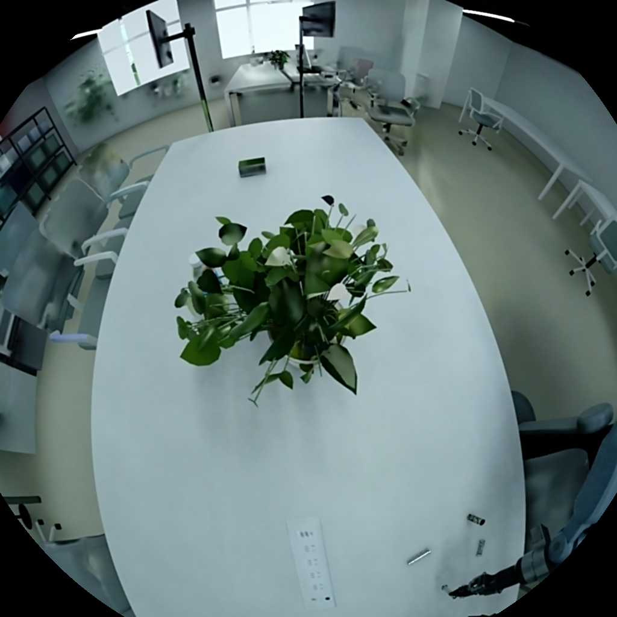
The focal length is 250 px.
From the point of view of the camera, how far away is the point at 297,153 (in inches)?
37.58

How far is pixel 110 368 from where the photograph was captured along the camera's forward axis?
0.533 meters

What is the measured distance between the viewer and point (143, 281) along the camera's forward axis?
0.660 metres

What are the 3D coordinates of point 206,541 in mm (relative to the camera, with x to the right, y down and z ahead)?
(-233, 536, 352)

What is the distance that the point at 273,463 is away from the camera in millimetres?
453

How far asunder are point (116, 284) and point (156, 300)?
215 millimetres

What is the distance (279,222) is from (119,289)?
578mm

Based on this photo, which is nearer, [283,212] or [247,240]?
[247,240]

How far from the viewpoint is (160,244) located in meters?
0.724

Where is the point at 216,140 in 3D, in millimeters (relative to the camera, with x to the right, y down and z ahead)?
(-498, -910, 1064)

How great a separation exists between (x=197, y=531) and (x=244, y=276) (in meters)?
0.584

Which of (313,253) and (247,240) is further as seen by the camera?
(247,240)

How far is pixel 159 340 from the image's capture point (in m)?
0.574

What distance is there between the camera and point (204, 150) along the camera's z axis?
101.5 centimetres

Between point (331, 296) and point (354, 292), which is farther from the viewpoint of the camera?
point (354, 292)

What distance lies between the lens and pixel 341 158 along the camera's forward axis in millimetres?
935

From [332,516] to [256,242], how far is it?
1.881 ft
